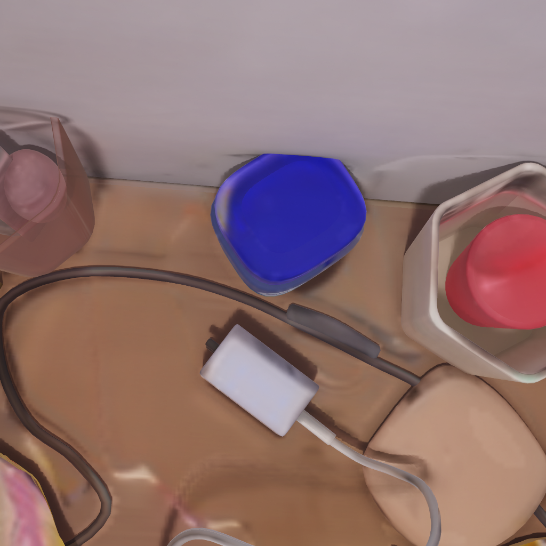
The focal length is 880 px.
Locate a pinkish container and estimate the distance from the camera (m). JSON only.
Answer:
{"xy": [66, 219], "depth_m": 0.365}

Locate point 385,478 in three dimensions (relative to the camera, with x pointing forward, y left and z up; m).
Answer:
(0.413, -0.053, -0.096)

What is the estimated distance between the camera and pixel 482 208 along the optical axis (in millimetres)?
403

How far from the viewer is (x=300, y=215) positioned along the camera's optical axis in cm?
36.9

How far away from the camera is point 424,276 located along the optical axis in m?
0.36

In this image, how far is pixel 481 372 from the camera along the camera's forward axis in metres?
0.39

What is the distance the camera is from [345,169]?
375 mm

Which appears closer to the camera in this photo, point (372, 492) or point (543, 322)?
point (543, 322)

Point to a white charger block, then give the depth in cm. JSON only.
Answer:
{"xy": [259, 367], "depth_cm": 38.6}

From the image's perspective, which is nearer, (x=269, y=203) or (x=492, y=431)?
(x=269, y=203)

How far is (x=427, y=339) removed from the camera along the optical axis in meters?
0.39

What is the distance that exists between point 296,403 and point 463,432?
0.09 m

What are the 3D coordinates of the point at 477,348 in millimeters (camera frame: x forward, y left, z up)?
(340, -79, -29)

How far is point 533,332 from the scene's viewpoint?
42.9 cm

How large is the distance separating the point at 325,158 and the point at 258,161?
28 mm

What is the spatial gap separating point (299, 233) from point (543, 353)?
0.12 metres

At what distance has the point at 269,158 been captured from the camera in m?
0.37

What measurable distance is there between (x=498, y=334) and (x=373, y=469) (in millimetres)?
90

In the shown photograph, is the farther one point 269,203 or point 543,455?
point 543,455
